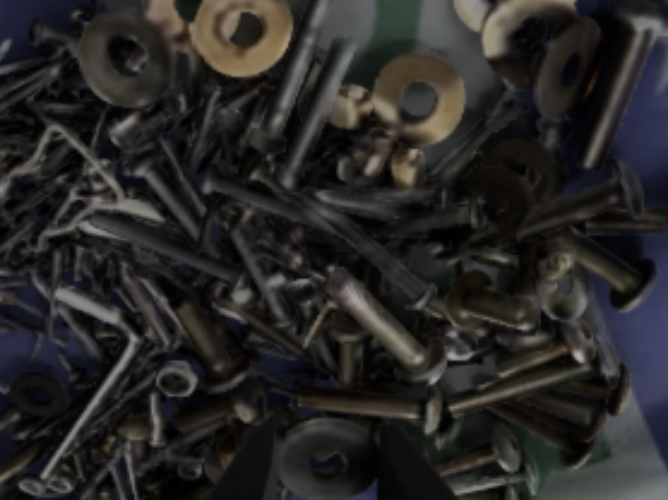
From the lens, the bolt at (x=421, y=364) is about 17.9 cm away.
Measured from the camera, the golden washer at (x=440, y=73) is 14.7 cm away.
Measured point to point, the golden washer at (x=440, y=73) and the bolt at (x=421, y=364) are 6.2 cm apart.
